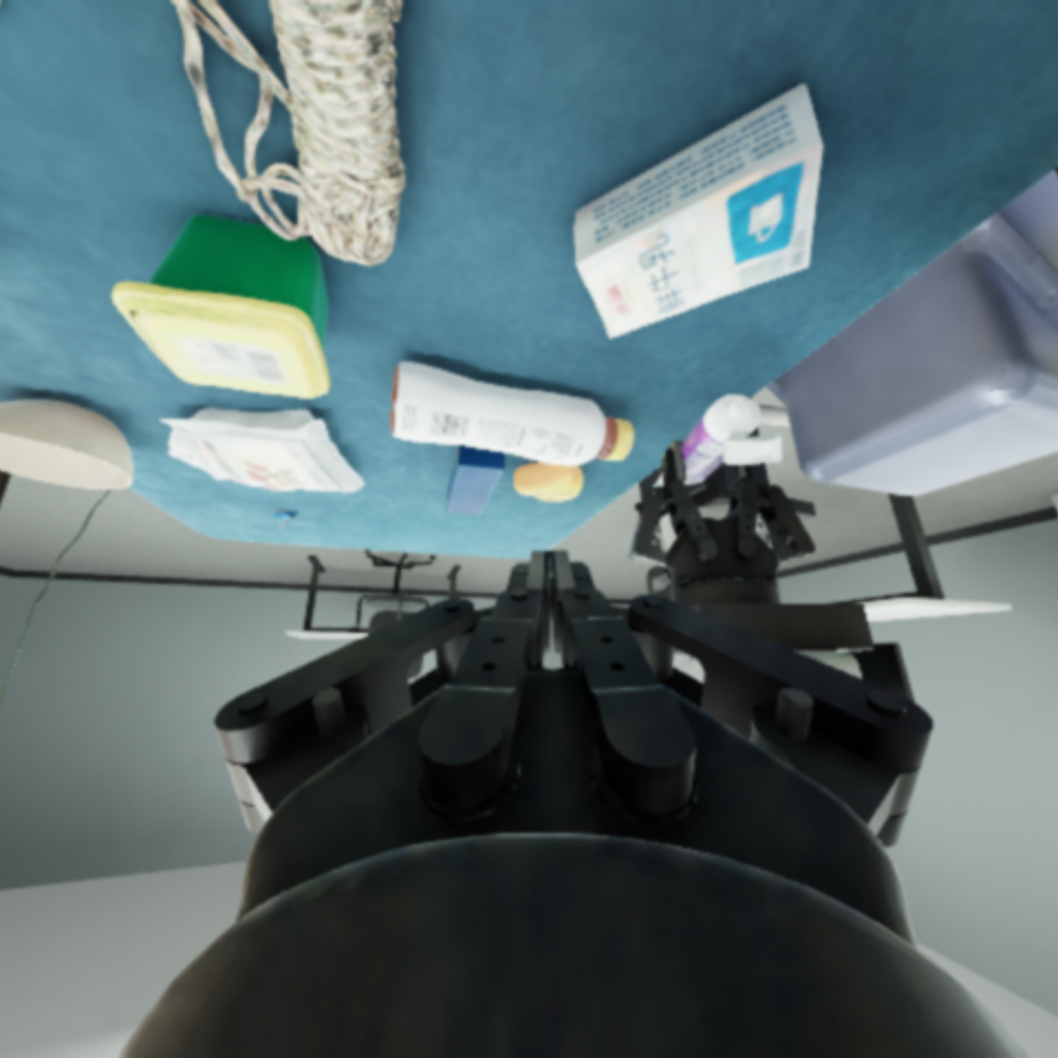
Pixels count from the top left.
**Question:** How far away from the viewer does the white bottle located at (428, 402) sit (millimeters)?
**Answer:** 319 mm.

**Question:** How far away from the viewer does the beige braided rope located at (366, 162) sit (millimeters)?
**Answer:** 177 mm.

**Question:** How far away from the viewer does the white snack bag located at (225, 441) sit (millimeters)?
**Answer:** 407 mm.

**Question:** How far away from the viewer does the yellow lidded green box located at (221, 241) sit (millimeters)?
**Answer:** 222 mm.

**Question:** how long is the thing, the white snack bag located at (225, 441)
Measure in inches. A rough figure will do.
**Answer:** 7 in.

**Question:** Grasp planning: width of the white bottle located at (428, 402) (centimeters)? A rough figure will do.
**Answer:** 5 cm.

